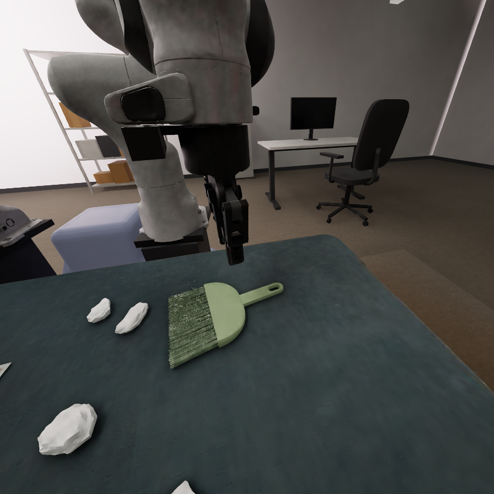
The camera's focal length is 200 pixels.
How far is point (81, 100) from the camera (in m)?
0.352
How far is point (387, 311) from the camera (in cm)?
32.6
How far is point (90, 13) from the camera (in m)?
0.346
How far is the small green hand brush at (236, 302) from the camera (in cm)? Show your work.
Real size ≈ 19.6 cm
Edges: (168, 333), (281, 283)
Apparent size = √((281 - 168)² + (333 - 283)²) = 124 px
Depth = focal length × real size / apparent size = 200 × 19.6 / 124 = 31.6 cm
